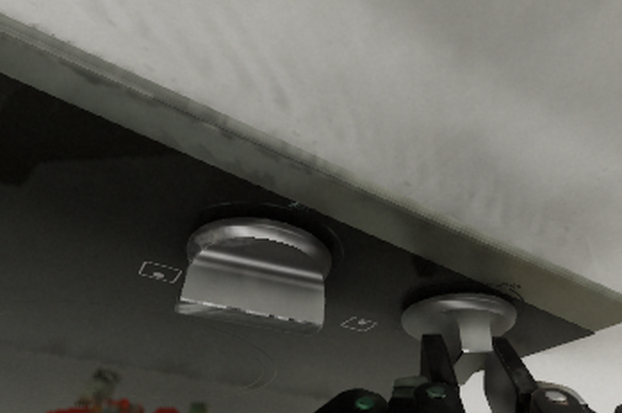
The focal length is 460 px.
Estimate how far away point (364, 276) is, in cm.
14.9
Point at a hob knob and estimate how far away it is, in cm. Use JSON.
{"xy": [273, 273], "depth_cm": 12.7}
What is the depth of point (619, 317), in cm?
17.5
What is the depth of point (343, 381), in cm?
24.9
